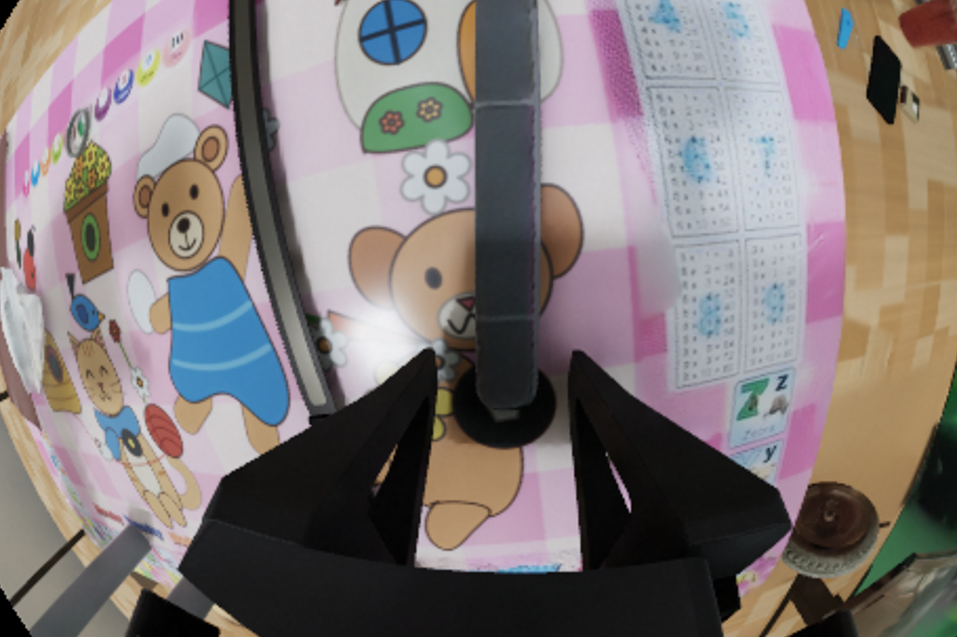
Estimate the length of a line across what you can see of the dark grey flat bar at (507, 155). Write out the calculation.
Physical size: about 1.9 cm
Endpoints: (475, 155), (540, 155)
Apparent size = 540 - 475 = 65 px
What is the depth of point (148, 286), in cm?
12.6
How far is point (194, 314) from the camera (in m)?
0.128
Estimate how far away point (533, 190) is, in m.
0.109
